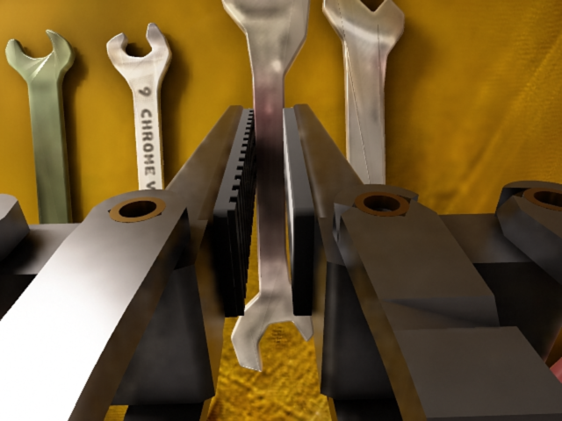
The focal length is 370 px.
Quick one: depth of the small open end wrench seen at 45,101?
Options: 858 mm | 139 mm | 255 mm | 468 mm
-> 139 mm
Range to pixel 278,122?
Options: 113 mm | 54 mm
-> 113 mm
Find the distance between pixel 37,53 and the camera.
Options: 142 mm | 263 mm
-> 142 mm
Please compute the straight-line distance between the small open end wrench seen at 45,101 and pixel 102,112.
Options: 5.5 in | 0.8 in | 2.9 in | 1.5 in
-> 0.8 in
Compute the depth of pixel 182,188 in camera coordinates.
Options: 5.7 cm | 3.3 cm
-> 5.7 cm
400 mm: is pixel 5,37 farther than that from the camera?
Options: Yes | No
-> No
